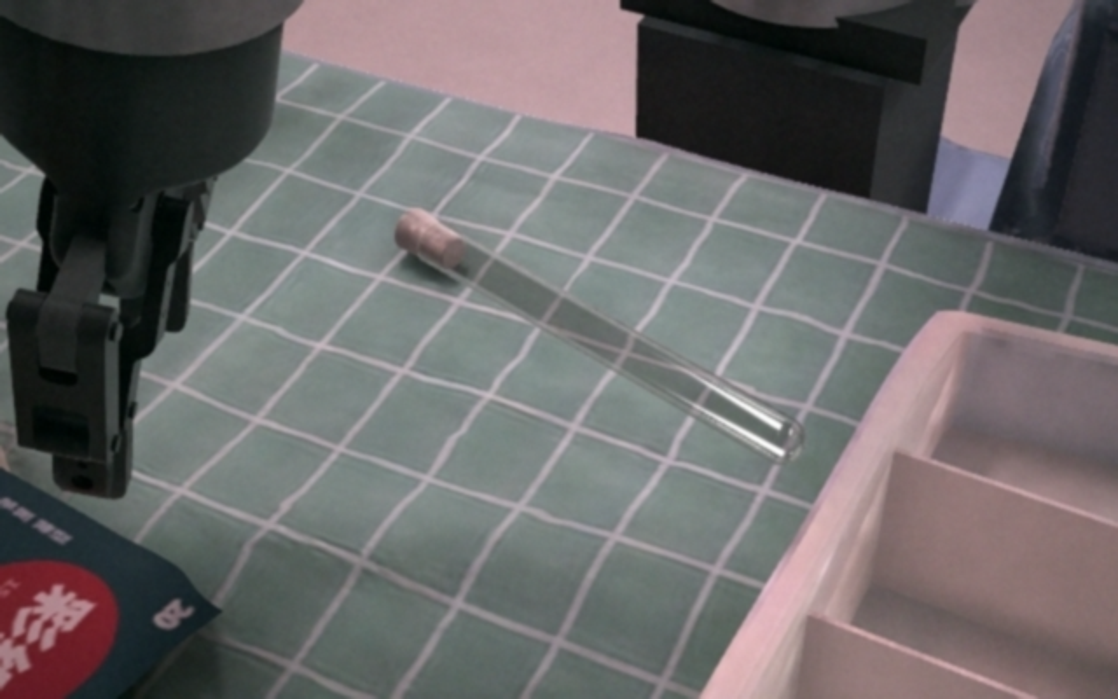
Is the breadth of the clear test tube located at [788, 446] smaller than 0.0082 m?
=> No
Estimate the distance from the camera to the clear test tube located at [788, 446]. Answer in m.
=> 0.580 m
